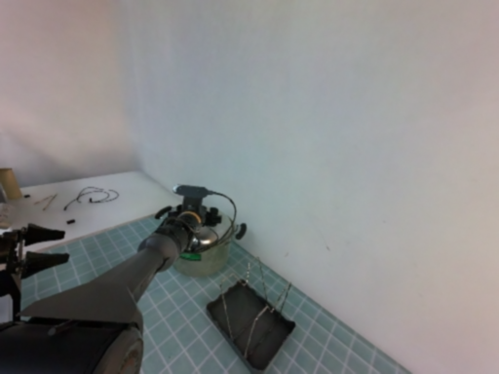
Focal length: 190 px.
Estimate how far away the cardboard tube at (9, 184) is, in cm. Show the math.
True size ≈ 14.1 cm
Edge pixels: (3, 168), (15, 199)
Apparent size = √((15 − 3)² + (199 − 168)²) = 33 px
Distance from the camera = focal length × true size / apparent size = 190 × 14.1 / 33 = 81.2 cm
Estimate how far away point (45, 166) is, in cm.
102.2
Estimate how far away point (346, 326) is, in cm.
51.6
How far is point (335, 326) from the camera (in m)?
0.51
